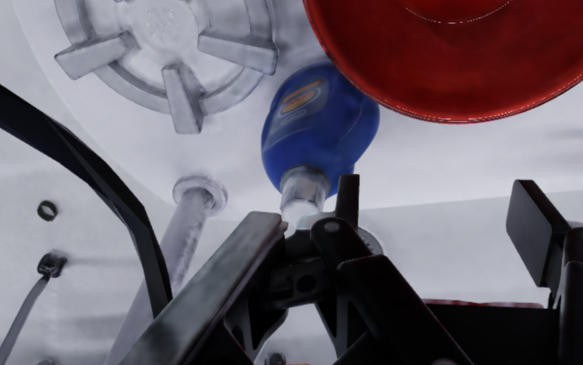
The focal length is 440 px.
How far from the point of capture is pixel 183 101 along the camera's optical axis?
301 mm

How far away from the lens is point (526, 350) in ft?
0.27

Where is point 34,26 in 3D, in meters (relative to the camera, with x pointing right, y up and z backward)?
(-0.162, 0.100, -0.311)

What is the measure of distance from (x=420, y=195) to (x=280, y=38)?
16.6cm

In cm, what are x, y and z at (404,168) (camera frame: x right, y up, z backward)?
(9.0, 1.1, -34.0)

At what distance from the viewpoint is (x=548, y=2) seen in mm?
218

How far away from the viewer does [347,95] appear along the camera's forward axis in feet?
0.84

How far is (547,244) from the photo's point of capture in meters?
0.12

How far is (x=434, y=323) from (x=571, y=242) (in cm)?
5.7

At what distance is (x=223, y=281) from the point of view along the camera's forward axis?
0.10 m

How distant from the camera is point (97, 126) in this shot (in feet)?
1.16

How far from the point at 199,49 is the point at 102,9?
0.07m

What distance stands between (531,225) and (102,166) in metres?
0.12

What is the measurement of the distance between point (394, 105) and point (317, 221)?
11.9 cm

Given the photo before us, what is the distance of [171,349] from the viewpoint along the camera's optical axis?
8.0 centimetres

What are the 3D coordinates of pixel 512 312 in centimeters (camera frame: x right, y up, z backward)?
(4.8, -2.8, -9.1)

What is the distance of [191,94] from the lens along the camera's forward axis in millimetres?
304
